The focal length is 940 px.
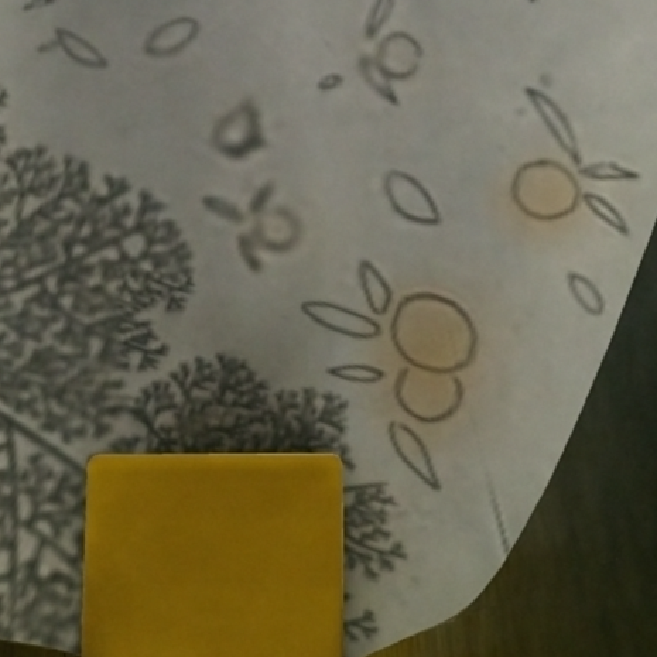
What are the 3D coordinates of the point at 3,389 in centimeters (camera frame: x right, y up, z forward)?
(-4.2, -0.8, 12.0)

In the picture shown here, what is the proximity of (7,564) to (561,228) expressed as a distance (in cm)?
8.3

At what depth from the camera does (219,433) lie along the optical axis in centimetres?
12.0

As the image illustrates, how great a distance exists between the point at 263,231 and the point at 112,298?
0.85 inches

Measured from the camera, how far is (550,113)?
0.126m

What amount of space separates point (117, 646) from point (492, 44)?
89mm

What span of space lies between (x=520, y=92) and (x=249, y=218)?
4.0 centimetres

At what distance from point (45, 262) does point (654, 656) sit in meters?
0.112

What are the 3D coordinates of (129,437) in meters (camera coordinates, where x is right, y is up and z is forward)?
(-0.025, -0.014, 0.119)

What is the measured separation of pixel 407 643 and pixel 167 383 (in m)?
0.072

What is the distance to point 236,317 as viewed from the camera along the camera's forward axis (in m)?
0.122

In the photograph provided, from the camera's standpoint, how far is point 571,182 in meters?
0.125

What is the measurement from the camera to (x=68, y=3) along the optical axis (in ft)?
0.419

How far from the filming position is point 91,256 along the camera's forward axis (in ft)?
0.403

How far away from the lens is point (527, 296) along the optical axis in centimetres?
12.2

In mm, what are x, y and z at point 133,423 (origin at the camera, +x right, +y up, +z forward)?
(-25, -12, 120)

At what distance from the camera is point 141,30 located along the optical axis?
0.127 m

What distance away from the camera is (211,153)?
0.125 metres
